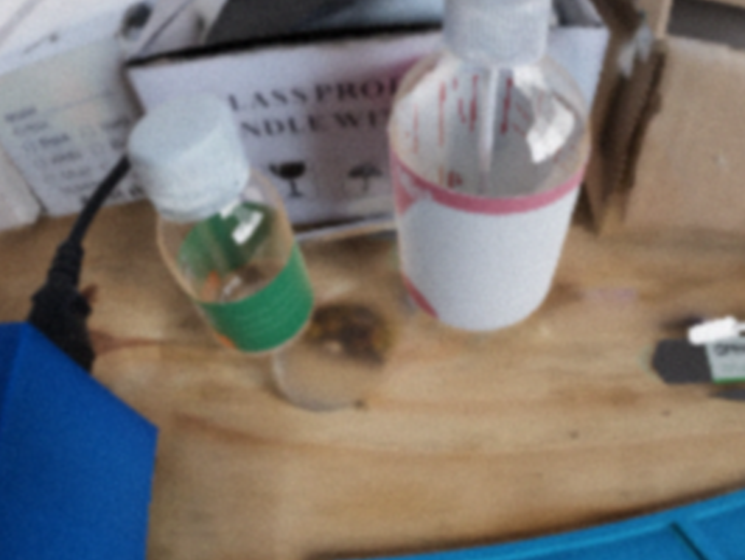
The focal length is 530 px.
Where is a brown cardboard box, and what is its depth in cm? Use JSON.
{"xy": [670, 110], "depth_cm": 17.4}
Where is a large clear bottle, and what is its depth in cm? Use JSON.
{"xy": [466, 189], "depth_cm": 13.6}
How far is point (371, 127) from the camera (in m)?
0.19
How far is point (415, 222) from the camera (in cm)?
16.0
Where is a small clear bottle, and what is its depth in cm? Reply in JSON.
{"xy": [261, 261], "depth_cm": 15.6}
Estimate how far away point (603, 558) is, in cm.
16.2
